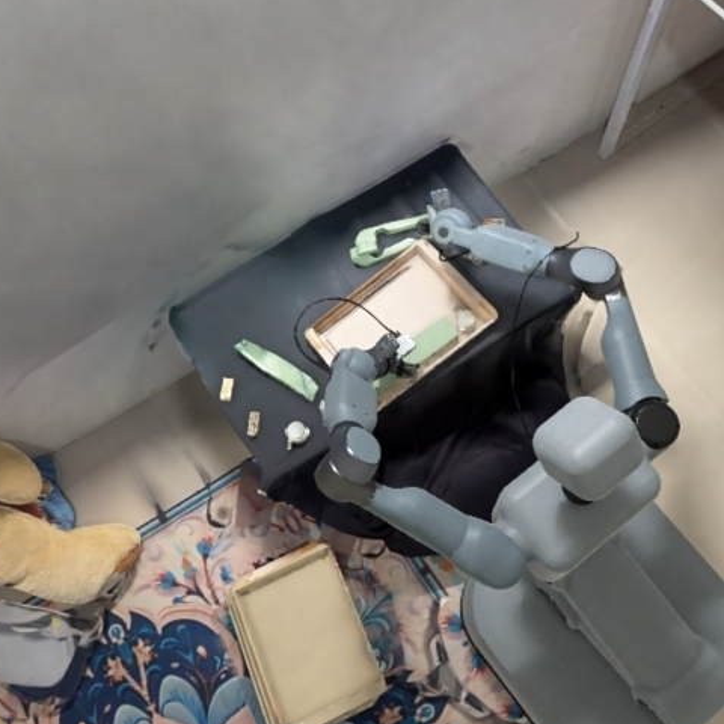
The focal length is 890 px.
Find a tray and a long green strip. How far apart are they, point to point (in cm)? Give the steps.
Tray: at (299, 637), depth ~ 229.7 cm
Long green strip: at (261, 358), depth ~ 224.0 cm
Difference across the image ~ 73.0 cm
Depth difference = 229.7 - 224.0 = 5.7 cm
Total distance = sqrt(difference across the image**2 + depth difference**2) = sqrt(73.0**2 + 5.7**2) = 73.2 cm
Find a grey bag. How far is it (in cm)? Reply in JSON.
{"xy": [46, 640], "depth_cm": 229.2}
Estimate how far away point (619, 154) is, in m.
2.941
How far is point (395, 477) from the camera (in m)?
2.310
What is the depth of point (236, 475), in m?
2.548
